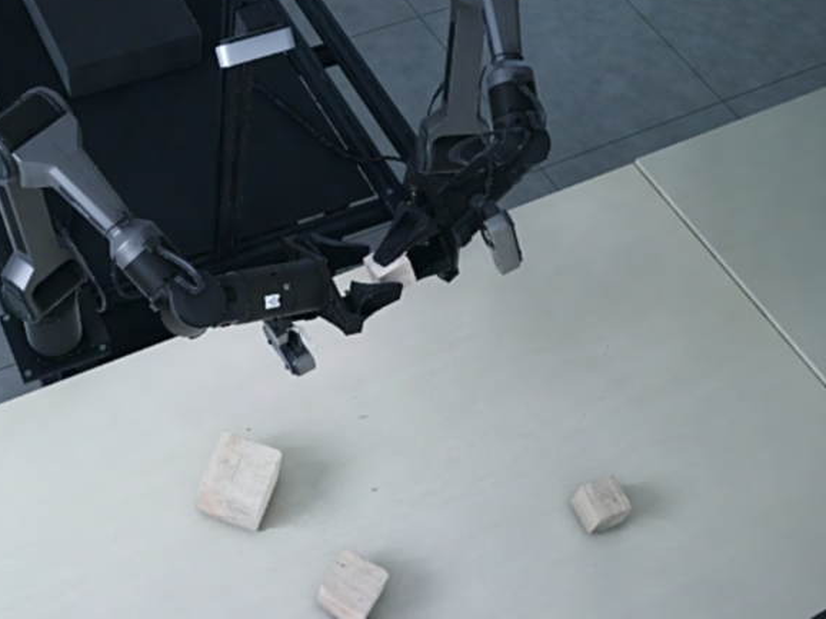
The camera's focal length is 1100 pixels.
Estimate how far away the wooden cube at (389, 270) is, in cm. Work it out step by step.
Real span ≈ 5.2 cm
Opposite edges: (367, 270), (414, 272)
Apparent span = √((414 − 367)² + (272 − 270)²) = 47 px
Distance = focal length × real span / apparent span = 1100 × 5.2 / 47 = 121.7 cm
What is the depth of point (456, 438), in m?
1.48
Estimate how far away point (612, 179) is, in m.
1.77
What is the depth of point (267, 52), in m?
1.23
